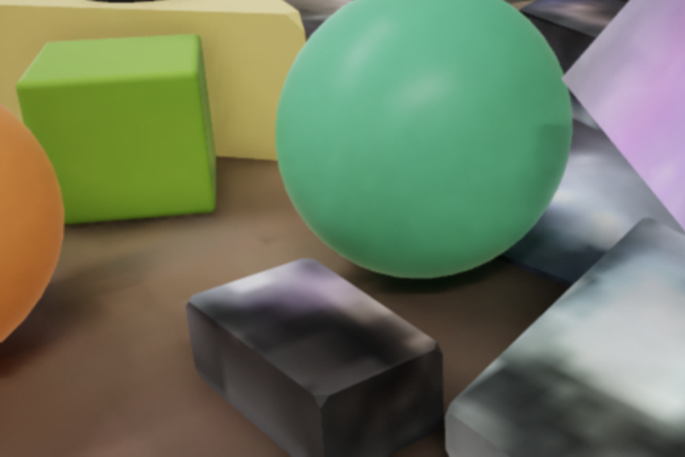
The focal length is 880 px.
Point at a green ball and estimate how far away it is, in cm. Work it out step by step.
Location: (399, 154)
Opposite edges: (275, 130), (573, 130)
Size in the image = 573 - 275 = 298 px
Real size: about 7.2 cm
Depth = focal length * real size / size in the image = 880 * 7.2 / 298 = 21.3 cm
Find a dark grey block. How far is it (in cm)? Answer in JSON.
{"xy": [343, 348], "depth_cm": 17.3}
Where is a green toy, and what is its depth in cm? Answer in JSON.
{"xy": [150, 163], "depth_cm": 27.1}
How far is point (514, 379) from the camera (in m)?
0.176
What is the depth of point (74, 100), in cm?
25.9
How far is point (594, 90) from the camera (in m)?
0.169
